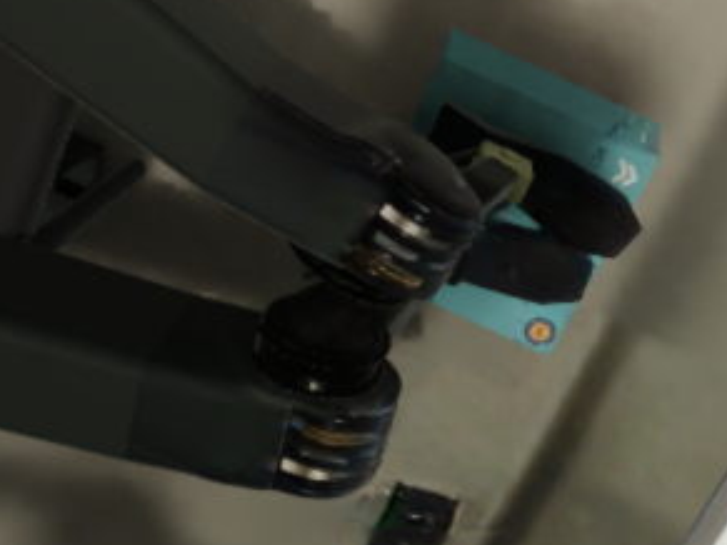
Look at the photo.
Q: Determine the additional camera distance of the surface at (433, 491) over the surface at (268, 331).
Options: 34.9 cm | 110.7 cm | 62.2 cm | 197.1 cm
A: 62.2 cm
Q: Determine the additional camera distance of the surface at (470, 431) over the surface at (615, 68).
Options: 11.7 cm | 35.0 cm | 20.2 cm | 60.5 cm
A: 20.2 cm
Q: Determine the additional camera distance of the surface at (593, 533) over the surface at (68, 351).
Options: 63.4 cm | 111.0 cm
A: 63.4 cm
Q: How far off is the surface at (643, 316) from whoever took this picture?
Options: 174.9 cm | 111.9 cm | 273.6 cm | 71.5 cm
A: 111.9 cm
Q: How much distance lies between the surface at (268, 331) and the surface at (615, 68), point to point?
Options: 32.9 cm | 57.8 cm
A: 57.8 cm
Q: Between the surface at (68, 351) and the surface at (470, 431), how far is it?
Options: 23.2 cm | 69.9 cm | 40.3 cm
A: 69.9 cm
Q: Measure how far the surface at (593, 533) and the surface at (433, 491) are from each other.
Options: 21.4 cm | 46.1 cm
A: 21.4 cm
